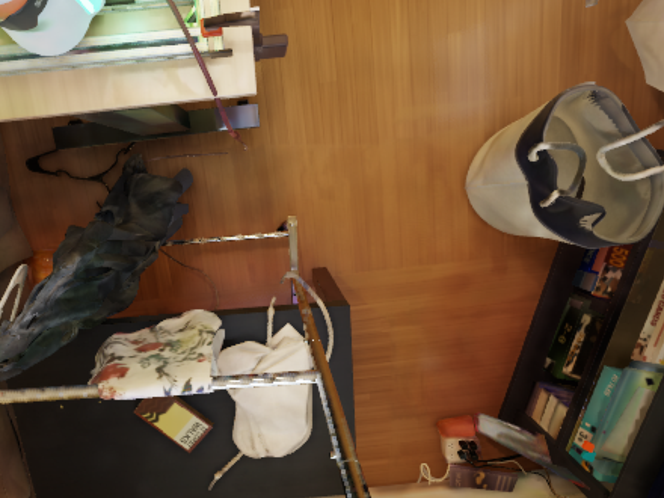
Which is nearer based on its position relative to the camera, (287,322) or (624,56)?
(287,322)

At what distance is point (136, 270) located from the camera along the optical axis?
3.645 ft

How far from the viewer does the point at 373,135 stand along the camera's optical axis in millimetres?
1538

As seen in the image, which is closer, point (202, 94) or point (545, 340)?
point (202, 94)

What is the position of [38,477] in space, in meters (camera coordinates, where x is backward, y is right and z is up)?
(-1.096, -0.816, -0.633)

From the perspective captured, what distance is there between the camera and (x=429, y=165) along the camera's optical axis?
1583 mm

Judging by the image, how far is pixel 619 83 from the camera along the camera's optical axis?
64.23 inches

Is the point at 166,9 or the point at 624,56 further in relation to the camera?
the point at 624,56

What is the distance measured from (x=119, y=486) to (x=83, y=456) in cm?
13.3

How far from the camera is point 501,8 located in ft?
5.04

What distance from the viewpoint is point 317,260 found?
5.179 ft

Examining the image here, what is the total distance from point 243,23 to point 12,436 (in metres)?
1.28

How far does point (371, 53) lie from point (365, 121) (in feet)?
0.65

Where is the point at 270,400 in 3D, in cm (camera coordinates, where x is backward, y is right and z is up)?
(-107.6, -15.8, -37.4)

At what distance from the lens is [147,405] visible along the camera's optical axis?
3.571ft

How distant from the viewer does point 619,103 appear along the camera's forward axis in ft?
3.90

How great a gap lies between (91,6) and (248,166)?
84.1cm
